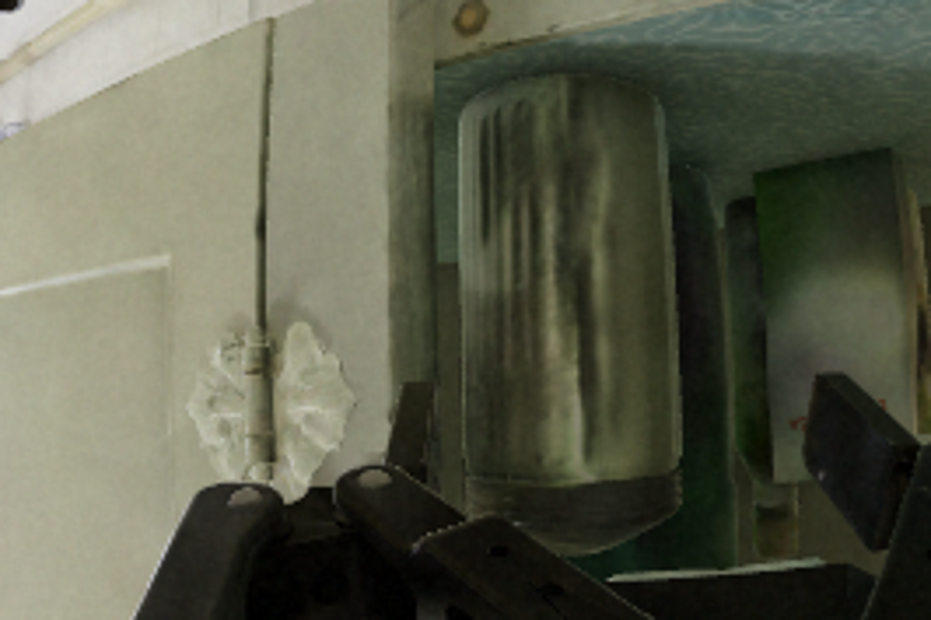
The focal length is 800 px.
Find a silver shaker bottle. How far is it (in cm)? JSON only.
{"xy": [579, 152], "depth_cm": 22.7}
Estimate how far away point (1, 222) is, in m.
0.306
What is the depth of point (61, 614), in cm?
27.5
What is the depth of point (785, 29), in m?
0.200
